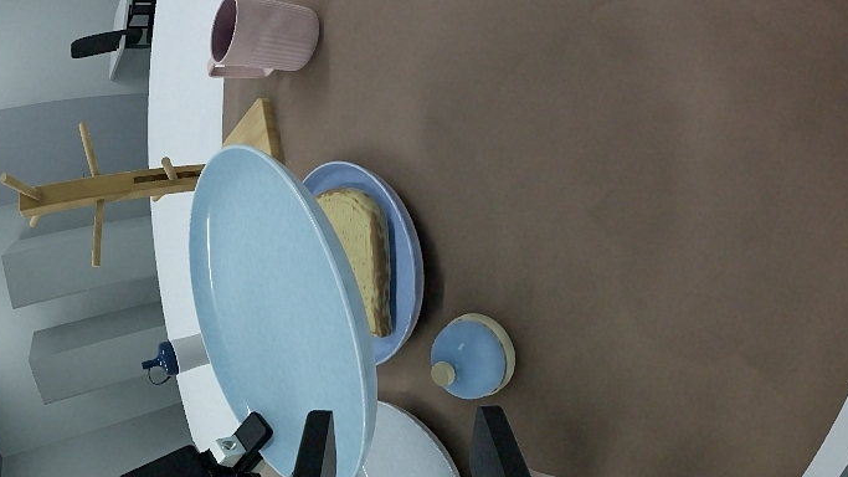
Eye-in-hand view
Measure the gap from the fingertips to the small light blue dome located at (472, 369). (Unit: cm) Answer in a sentence.
Distance is 16.9cm.
Is the gripper pointing at the light blue plate located at (260, 226) tightly enough, meaning within 4cm? Answer yes or no.
no
If you want to line up with the pink mug located at (289, 40), is it a left or a right move? Tell me briefly.
Left for the pink mug located at (289, 40).
What is the Euclidean distance from the gripper fingertips to the blue plate located at (401, 314) in cm? Answer in a sentence.
That's about 24.4cm.
What is the up/down distance the TCP must travel in the tool frame to align with the pink mug located at (289, 40) in cm? Answer in a sentence.
Moving 19.7cm up aligns it.
Is point (765, 332) to the gripper's left or to its right? Answer in a sentence.
That's right.
